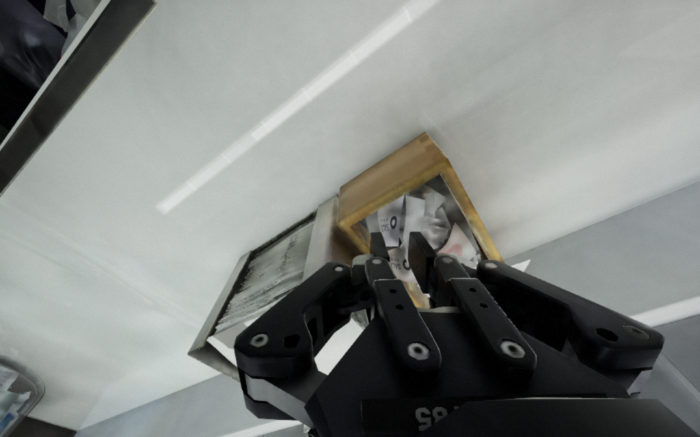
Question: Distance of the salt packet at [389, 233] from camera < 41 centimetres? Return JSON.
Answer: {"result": true}

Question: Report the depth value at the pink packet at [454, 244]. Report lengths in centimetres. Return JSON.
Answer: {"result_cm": 21.3}

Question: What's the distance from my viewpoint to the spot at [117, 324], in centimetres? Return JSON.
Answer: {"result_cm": 37.4}

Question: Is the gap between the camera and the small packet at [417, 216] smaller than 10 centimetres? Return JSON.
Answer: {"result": false}

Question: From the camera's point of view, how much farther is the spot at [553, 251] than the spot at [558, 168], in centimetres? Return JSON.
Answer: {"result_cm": 3.7}

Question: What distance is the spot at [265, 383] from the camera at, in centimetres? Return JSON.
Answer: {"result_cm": 7.7}

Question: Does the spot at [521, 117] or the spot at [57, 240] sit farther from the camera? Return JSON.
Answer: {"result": "spot at [57, 240]"}

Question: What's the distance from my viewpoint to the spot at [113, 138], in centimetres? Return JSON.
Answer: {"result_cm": 22.4}

